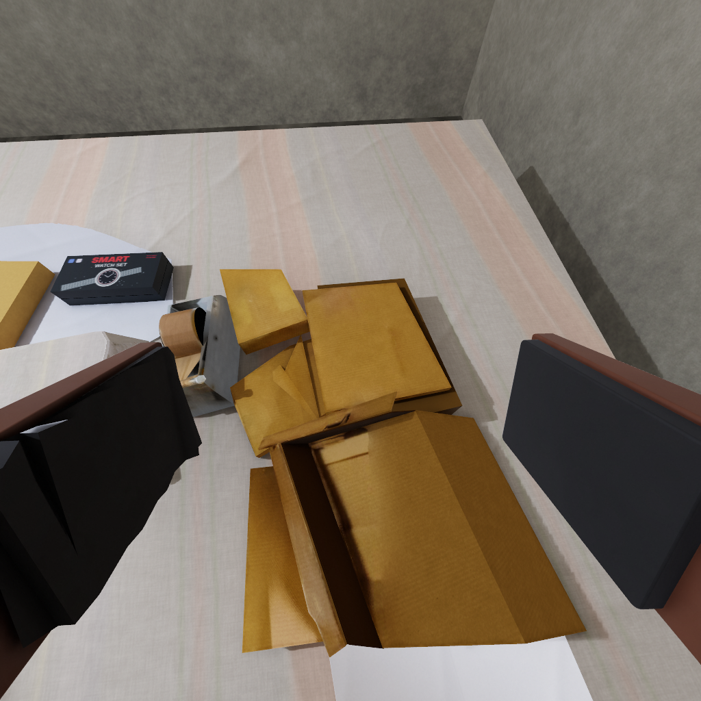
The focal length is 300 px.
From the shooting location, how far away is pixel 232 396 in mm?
496

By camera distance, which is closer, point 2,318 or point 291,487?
point 291,487

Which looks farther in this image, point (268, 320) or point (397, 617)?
point (268, 320)

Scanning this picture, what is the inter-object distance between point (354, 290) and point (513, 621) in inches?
18.59

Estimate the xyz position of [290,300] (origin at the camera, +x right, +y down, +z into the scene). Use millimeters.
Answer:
(-107, -88, 530)

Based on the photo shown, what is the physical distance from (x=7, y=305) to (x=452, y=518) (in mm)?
839

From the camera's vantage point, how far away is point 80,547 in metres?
0.039

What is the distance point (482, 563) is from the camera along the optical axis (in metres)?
0.318

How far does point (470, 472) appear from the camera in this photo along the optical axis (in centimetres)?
40.1

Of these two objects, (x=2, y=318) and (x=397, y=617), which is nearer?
(x=397, y=617)

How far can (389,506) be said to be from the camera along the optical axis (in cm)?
34.1

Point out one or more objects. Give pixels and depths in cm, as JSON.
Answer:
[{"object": "black smartwatch box", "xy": [126, 268], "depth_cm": 59.5}, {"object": "open brown cardboard box", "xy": [364, 522], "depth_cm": 33.4}]

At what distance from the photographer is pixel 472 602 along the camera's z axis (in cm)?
30.3

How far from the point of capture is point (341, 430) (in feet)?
1.216

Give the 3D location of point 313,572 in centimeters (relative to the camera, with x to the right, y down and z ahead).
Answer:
(-3.6, 21.8, 29.3)

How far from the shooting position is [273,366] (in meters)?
0.519

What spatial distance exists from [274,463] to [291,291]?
305 mm

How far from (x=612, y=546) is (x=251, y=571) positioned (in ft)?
1.468
